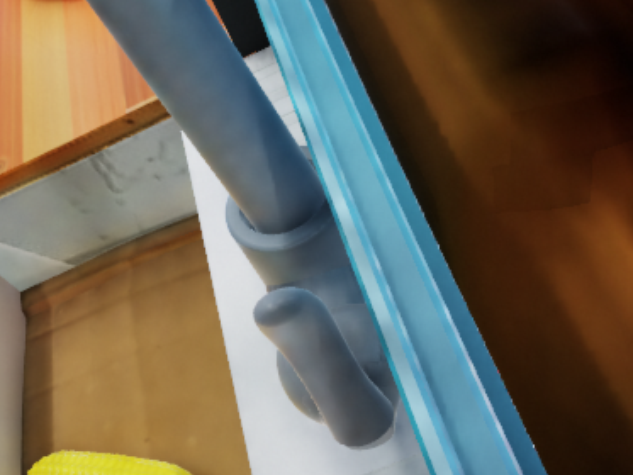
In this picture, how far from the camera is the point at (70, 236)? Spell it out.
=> Four hundred thirty-seven millimetres
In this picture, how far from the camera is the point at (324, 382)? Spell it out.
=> One hundred eighty millimetres
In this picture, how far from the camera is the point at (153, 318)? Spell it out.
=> Four hundred twenty-four millimetres
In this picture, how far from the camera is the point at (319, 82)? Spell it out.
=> Ninety-seven millimetres
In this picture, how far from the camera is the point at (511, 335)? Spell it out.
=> One hundred fifteen millimetres
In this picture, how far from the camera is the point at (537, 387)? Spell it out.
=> One hundred ten millimetres
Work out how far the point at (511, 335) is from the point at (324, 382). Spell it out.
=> Seventy-three millimetres
